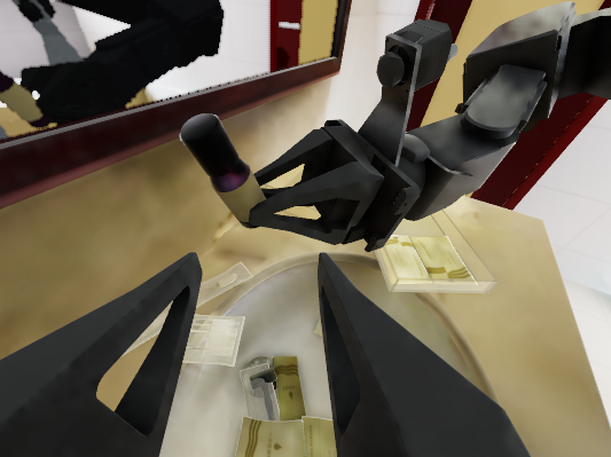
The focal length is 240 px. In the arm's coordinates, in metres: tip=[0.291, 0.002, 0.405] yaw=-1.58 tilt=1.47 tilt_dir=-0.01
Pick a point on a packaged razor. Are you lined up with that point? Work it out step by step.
Packaged razor: pixel (264, 394)
Going straight down, the gripper lands at: (265, 421)
Error right in the image: about -0.004 m
Error up in the image: about 0.034 m
Image right, in the arm's axes = (cos(yaw), sin(yaw)) = (cos(-1.58), sin(-1.58)) = (-0.009, -1.000)
Image up, in the arm's axes = (-sin(yaw), cos(yaw)) = (1.000, -0.009)
Move = error right * image right + error up * image up = -0.004 * (-0.009, -1.000) + 0.034 * (1.000, -0.009) = (0.034, 0.004) m
Goal = tip + move = (0.291, 0.002) + (0.034, 0.004) = (0.325, 0.006) m
Length of the move = sqrt(0.034^2 + 0.004^2) = 0.034 m
Lined up (within 0.02 m)? 0.034 >= 0.02, so no
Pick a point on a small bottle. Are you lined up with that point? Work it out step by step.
Small bottle: pixel (235, 183)
Going straight down, the gripper lands at: (265, 421)
Error right in the image: about -0.017 m
Error up in the image: about 0.046 m
Image right, in the arm's axes = (cos(yaw), sin(yaw)) = (cos(-1.58), sin(-1.58)) = (-0.009, -1.000)
Image up, in the arm's axes = (-sin(yaw), cos(yaw)) = (1.000, -0.009)
Move = error right * image right + error up * image up = -0.017 * (-0.009, -1.000) + 0.046 * (1.000, -0.009) = (0.046, 0.017) m
Goal = tip + move = (0.291, 0.002) + (0.046, 0.017) = (0.337, 0.019) m
Length of the move = sqrt(0.046^2 + 0.017^2) = 0.049 m
Lined up (within 0.02 m)? 0.049 >= 0.02, so no
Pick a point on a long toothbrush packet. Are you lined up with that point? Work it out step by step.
Long toothbrush packet: pixel (217, 284)
Going straight down, the gripper lands at: (265, 421)
Error right in the image: about -0.073 m
Error up in the image: about 0.122 m
Image right, in the arm's axes = (cos(yaw), sin(yaw)) = (cos(-1.58), sin(-1.58)) = (-0.009, -1.000)
Image up, in the arm's axes = (-sin(yaw), cos(yaw)) = (1.000, -0.009)
Move = error right * image right + error up * image up = -0.073 * (-0.009, -1.000) + 0.122 * (1.000, -0.009) = (0.123, 0.072) m
Goal = tip + move = (0.291, 0.002) + (0.123, 0.072) = (0.414, 0.074) m
Length of the move = sqrt(0.123^2 + 0.072^2) = 0.143 m
Lined up (within 0.02 m)? 0.143 >= 0.02, so no
